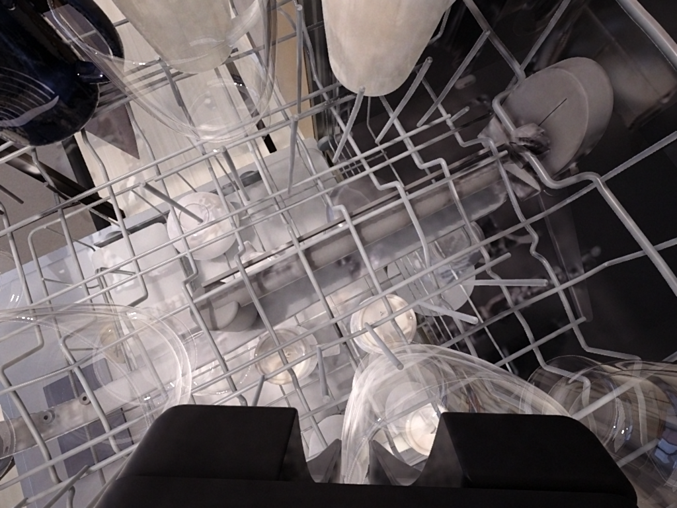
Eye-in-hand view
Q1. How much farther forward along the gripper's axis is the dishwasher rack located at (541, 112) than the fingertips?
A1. 12.9 centimeters

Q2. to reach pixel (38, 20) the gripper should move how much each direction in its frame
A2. left by 19.9 centimeters; up by 18.2 centimeters; forward by 14.4 centimeters

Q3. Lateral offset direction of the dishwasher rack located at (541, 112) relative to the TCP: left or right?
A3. right

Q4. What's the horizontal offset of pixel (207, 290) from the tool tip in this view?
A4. left by 10.0 centimeters

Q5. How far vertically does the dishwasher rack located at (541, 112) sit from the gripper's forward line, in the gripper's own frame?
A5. up by 13.0 centimeters

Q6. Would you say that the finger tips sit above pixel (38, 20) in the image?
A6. no

